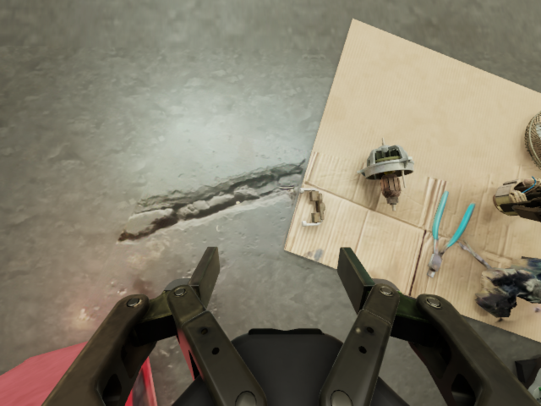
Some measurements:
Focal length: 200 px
estimated depth of the wound stator located at x=518, y=189 - 52.7 centimeters
the cloth rag located at x=500, y=299 / the teal handled pliers located at x=432, y=270 distance - 16.2 centimeters
the small fan located at x=530, y=123 distance to camera - 58.4 centimeters
estimated 3D distance, the motor bracket located at x=315, y=216 to the small fan located at x=530, y=123 - 69.8 centimeters
measured distance the wound stator located at x=518, y=189 to the point at x=292, y=252 - 61.6 centimeters
depth reading for the rotor located at x=385, y=159 - 47.1 centimeters
camera-to-motor bracket located at x=315, y=216 distance - 50.8 centimeters
